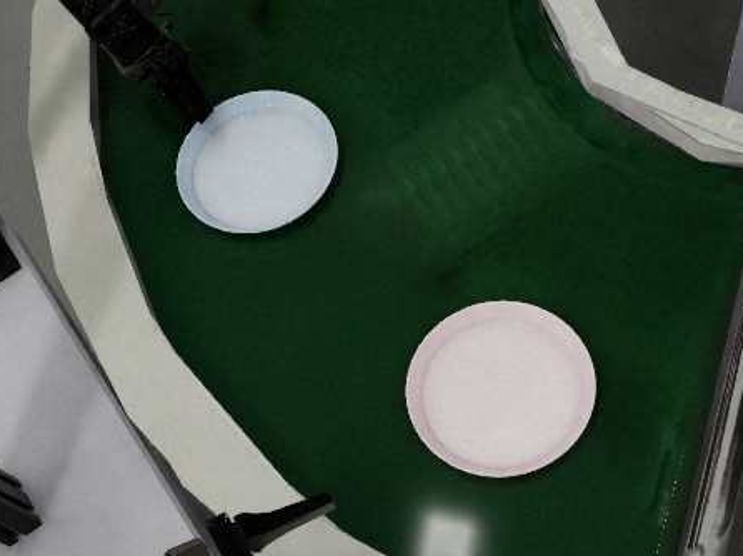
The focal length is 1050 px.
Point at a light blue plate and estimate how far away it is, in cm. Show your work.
Position in the image: (234, 188)
Edge pixels: (177, 162), (336, 162)
Span in pixels = 336 − 177 = 159 px
Actual span ≈ 17.8 cm
Distance from the camera = focal length × actual span / span in pixels = 1050 × 17.8 / 159 = 117.5 cm
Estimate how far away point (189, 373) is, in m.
1.035
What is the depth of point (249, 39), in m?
1.221
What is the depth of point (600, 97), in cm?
110.5
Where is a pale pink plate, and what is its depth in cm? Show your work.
Position in the image: (512, 402)
Edge pixels: (406, 389), (596, 389)
Span in pixels = 596 − 406 = 190 px
Actual span ≈ 18.0 cm
Distance from the camera = focal length × actual span / span in pixels = 1050 × 18.0 / 190 = 99.5 cm
